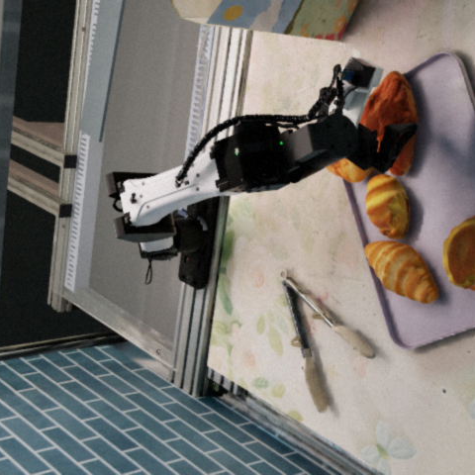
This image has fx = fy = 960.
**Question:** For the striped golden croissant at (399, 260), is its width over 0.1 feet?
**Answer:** Yep

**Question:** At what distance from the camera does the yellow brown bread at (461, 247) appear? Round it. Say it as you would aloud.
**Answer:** Four feet

